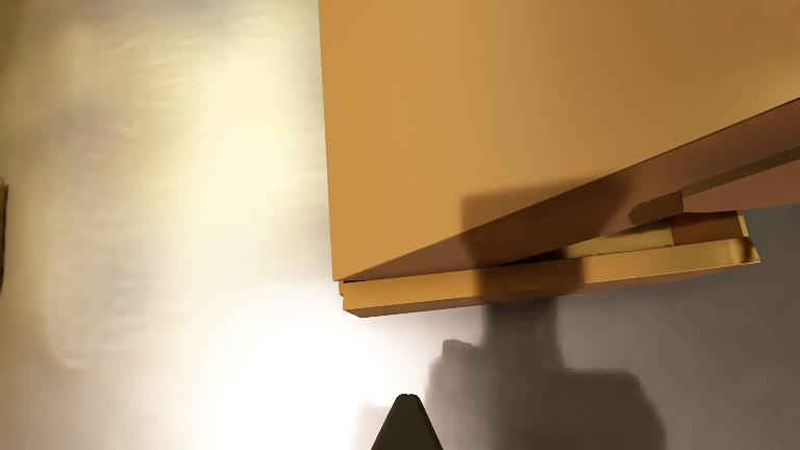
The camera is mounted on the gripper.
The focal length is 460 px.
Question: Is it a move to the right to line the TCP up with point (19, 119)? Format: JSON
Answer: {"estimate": false}

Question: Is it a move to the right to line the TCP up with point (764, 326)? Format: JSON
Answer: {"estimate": true}

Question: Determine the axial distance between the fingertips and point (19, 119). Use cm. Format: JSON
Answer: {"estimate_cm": 12.4}

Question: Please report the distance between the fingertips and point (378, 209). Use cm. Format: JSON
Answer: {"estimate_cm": 5.1}

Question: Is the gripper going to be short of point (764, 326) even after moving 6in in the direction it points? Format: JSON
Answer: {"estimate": false}

